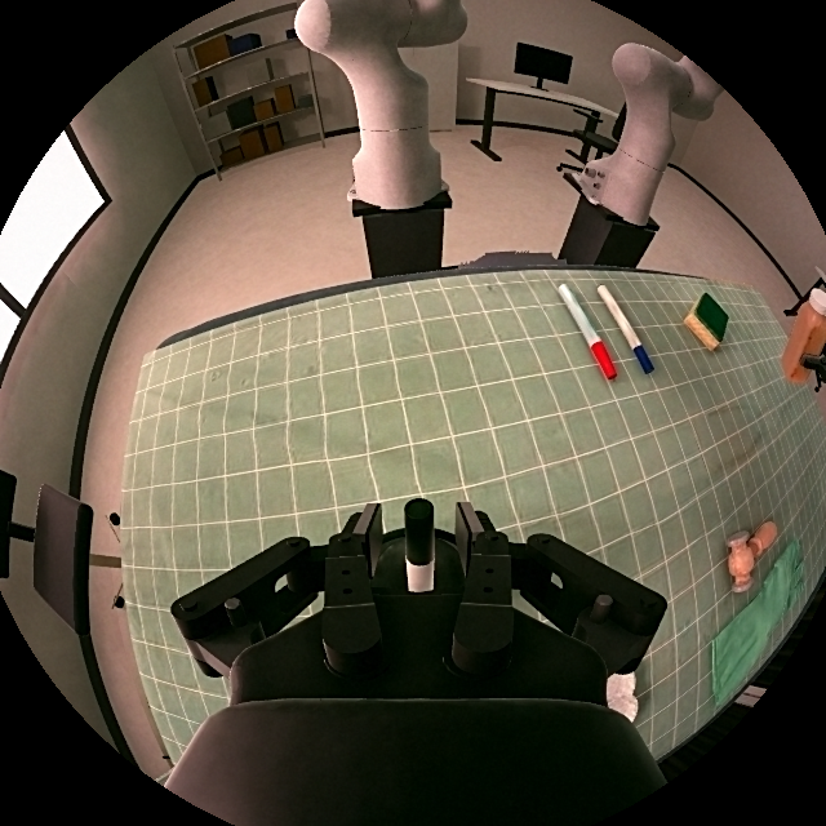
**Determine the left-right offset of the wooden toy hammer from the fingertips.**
Right: 37.6 centimeters.

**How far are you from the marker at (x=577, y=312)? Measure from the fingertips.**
32.5 centimeters.

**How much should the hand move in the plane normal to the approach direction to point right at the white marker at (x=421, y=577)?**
Right: 0.2 centimeters and down: 4.1 centimeters.

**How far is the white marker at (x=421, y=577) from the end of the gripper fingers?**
4.2 centimeters.

